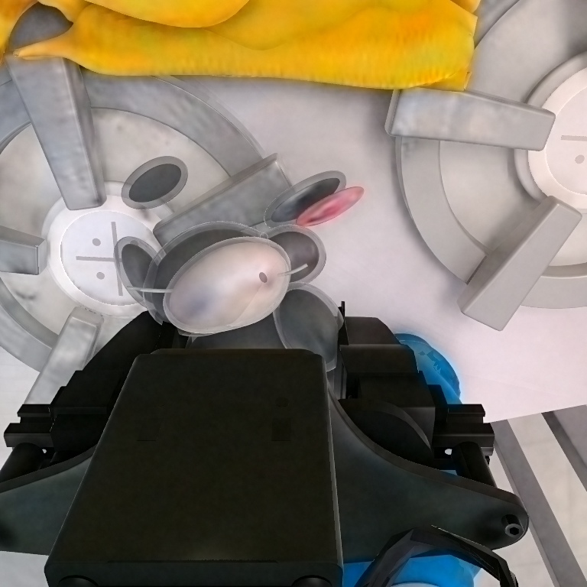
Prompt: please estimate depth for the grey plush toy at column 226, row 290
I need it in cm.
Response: 12.4 centimeters.

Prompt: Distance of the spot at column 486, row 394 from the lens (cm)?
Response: 24.6 centimeters.

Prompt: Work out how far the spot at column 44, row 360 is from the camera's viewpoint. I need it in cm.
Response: 22.5 centimeters.

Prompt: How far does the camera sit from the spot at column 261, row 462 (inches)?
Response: 2.5 inches.

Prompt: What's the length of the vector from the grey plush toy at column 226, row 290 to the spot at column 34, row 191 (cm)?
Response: 11.4 centimeters.

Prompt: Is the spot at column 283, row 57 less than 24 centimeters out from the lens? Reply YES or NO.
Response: YES.

